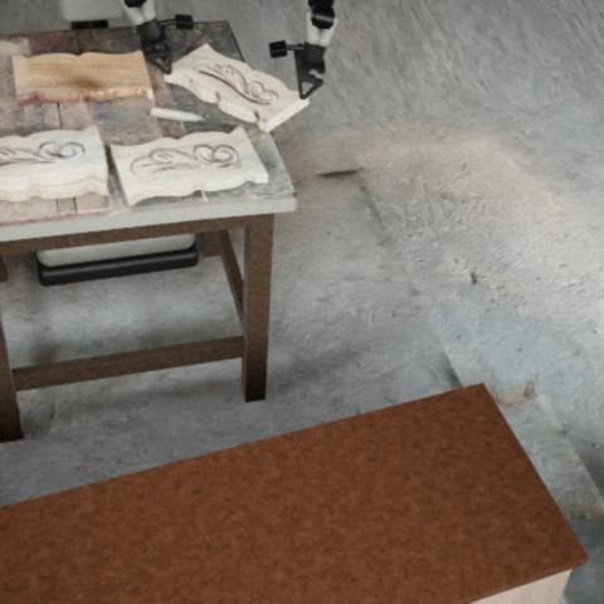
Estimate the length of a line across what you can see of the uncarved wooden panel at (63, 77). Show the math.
Real size ≈ 32.8 cm
Edges: (15, 80), (148, 73)
Size in pixels = √((148 − 15)² + (80 − 73)²) = 133 px
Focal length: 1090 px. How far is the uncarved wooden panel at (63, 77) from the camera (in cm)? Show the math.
Depth = focal length × real size / size in pixels = 1090 × 32.8 / 133 = 268.8 cm
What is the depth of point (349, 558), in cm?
203.7
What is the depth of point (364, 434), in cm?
225.1
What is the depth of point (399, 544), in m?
2.07
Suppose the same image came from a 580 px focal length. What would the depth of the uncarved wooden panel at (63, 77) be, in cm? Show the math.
Depth = focal length × real size / size in pixels = 580 × 32.8 / 133 = 143.0 cm
